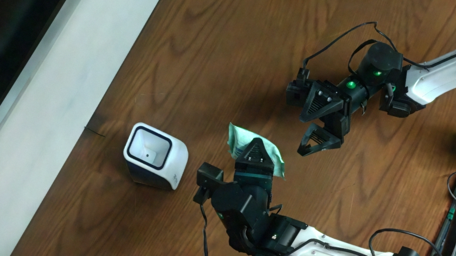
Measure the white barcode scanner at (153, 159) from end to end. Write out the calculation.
True size ≈ 10.9 cm
Edges: (144, 183), (165, 132)
Size in pixels = √((165 − 144)² + (183 − 132)²) = 55 px
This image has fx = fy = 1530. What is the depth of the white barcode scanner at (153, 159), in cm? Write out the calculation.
Depth = focal length × true size / size in pixels = 1530 × 10.9 / 55 = 303.2 cm
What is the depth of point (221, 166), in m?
3.045
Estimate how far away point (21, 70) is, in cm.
276.6
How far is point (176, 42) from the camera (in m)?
3.202
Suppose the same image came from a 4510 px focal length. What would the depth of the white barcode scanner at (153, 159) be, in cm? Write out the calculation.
Depth = focal length × true size / size in pixels = 4510 × 10.9 / 55 = 893.8 cm
